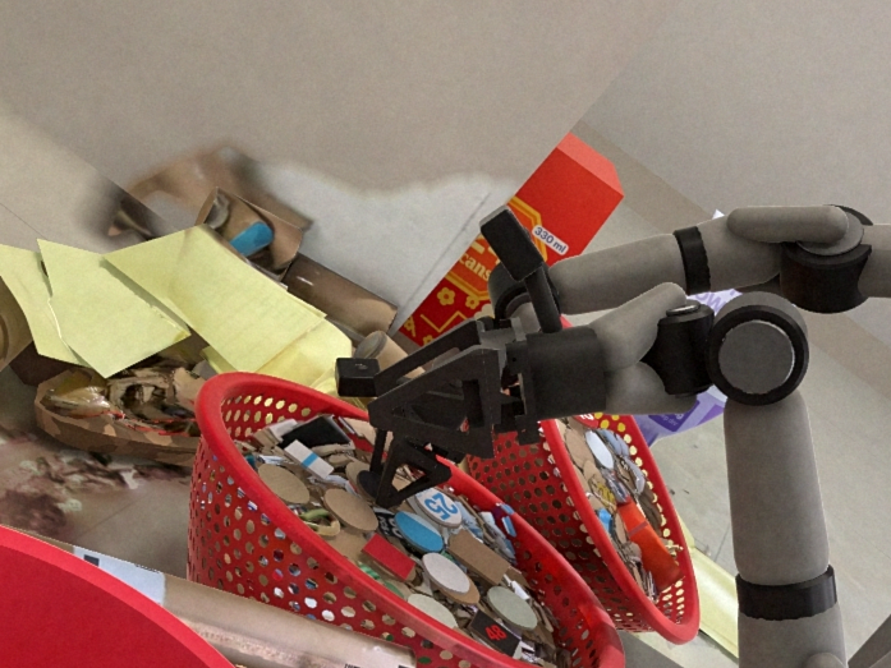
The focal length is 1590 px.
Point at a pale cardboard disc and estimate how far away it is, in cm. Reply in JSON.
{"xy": [519, 618], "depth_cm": 155.8}
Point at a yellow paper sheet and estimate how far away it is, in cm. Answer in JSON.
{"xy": [211, 282], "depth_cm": 187.6}
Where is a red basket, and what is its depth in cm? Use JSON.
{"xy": [581, 592], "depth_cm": 161.3}
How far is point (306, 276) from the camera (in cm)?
215.8
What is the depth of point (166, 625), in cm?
92.3
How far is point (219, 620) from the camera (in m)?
1.197
